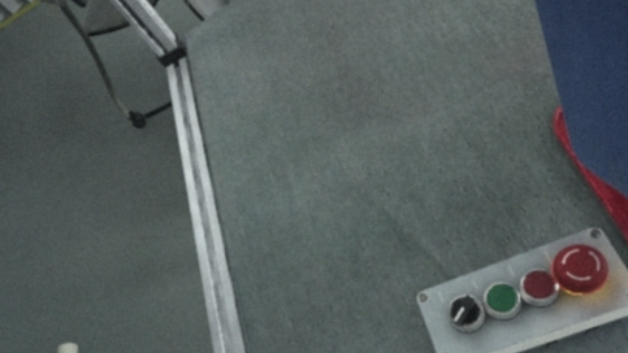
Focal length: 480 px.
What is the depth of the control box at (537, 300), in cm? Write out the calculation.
True size ≈ 15.9 cm
Edges: (431, 340), (626, 268)
Size in pixels = √((626 - 431)² + (340 - 268)²) = 208 px
Distance = focal length · true size / size in pixels = 480 · 15.9 / 208 = 36.7 cm
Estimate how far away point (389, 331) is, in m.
0.484
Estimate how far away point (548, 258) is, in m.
0.391
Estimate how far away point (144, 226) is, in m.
1.729
